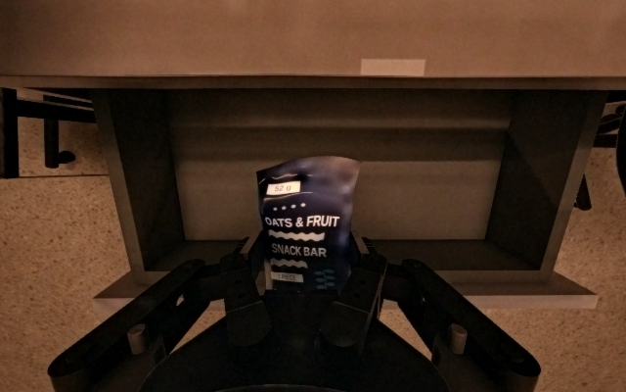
Of the two, the point at [504, 207] and the point at [106, 306], the one nearest the camera is the point at [106, 306].
In this image, the point at [282, 125] is behind the point at [310, 218] by roughly 16.9 cm.
Looking through the camera, the point at [135, 318] is about 7.4 cm away.
From the viewpoint of this photo, the point at [444, 31] is 8.8 cm away.
The scene depth at the point at [320, 106] is 30.6 cm.
As the crow flies, the point at [282, 125] to the point at [444, 31] is 24.8 cm.
